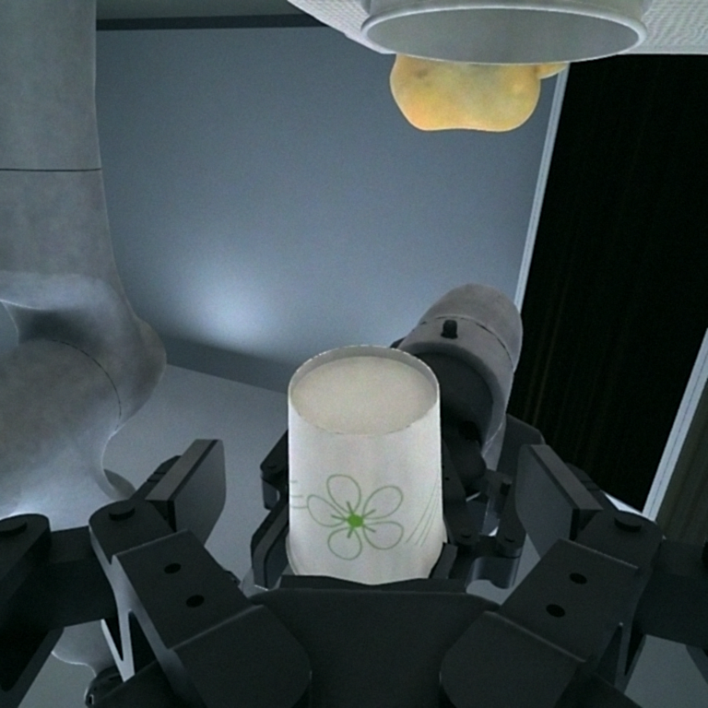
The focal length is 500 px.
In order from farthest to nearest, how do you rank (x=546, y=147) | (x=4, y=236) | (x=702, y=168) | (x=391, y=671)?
(x=546, y=147)
(x=702, y=168)
(x=4, y=236)
(x=391, y=671)

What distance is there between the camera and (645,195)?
3.964 feet

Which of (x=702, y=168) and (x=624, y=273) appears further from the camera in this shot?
(x=624, y=273)

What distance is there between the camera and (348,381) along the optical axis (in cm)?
18.6

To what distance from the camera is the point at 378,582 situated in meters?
0.185

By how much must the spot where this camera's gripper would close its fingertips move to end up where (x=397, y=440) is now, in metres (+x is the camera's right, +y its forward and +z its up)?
(0.009, 0.005, 0.006)

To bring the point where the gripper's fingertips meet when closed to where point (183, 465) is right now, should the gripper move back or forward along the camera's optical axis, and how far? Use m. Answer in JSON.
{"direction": "back", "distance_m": 0.027}

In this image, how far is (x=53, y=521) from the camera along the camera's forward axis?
0.403m

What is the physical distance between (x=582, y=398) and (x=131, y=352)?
1.313m

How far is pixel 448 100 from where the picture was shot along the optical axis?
0.515m

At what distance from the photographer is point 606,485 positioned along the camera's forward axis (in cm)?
143.0

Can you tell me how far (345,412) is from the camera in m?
0.170

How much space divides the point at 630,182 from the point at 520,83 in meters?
0.912

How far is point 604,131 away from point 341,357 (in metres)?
1.354

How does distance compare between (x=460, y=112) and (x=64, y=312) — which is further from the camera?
(x=460, y=112)

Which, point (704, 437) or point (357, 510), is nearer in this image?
point (357, 510)

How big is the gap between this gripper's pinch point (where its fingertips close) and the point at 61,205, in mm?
317

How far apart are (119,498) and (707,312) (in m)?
1.265

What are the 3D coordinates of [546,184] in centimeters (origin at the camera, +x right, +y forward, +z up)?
(53.9, 140.0, 47.5)

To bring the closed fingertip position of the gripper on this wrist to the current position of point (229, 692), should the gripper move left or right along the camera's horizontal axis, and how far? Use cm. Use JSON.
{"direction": "left", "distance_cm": 1.8}

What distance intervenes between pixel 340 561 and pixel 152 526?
10.1 cm

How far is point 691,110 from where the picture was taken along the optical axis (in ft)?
3.620

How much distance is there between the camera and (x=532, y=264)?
1.480 meters

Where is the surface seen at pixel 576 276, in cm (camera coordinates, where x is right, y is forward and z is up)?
(61.6, 138.1, 21.6)

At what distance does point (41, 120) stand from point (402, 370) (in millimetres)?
302

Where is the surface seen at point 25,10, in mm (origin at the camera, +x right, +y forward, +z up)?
(-196, 297, 204)

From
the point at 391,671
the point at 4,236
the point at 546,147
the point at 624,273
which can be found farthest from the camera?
the point at 546,147
